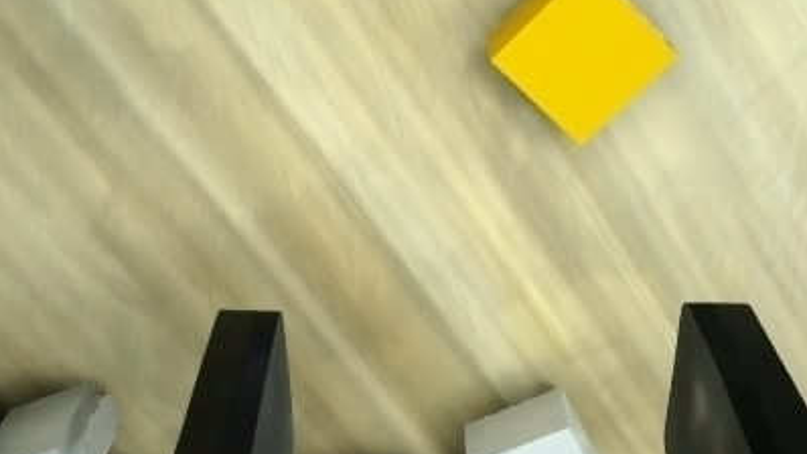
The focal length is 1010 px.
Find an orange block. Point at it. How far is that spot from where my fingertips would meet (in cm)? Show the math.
Where the fingertips would meet: at (477, 364), depth ≈ 12.8 cm
Orange block: at (572, 17), depth ≈ 23.7 cm
Forward = object depth - fingertip depth = 23.7 - 12.8 = 10.9 cm
Right of the fingertips ≈ 2.9 cm
Down from the fingertips ≈ -6.0 cm
Distance = sqrt(forward^2 + right^2 + down^2) = sqrt(10.9^2 + 2.9^2 + (-6.0)^2) = 12.8 cm
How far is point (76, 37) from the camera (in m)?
0.266
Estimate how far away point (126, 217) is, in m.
0.286
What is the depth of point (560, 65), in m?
0.242
